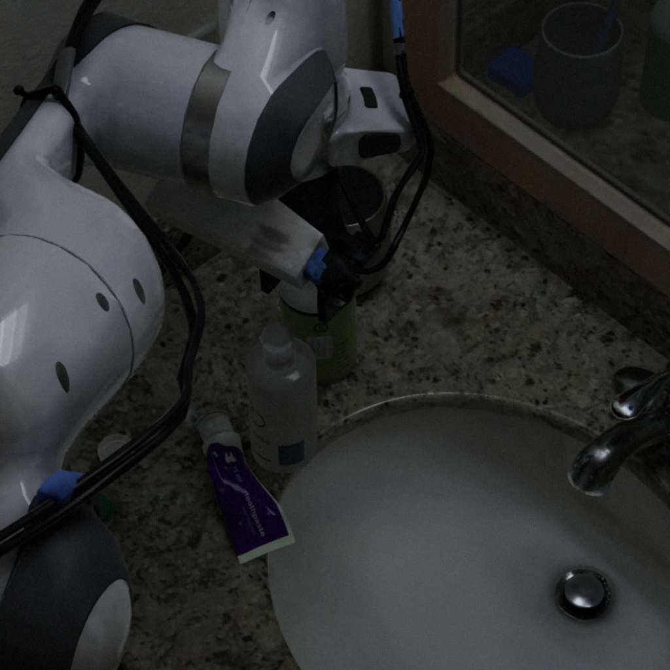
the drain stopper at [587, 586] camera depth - 1.66 meters
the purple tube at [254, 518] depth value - 1.53 meters
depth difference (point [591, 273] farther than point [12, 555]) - 0.79 meters
